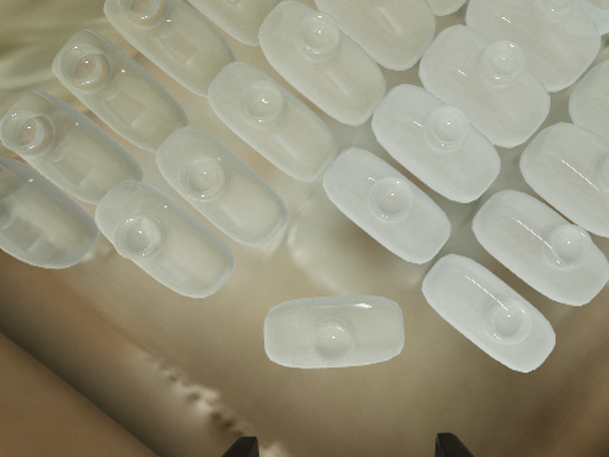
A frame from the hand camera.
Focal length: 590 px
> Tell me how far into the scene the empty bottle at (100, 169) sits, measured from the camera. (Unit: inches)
6.5
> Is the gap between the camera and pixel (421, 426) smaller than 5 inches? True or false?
False.
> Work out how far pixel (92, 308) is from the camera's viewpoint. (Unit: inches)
7.7
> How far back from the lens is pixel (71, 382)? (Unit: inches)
7.7
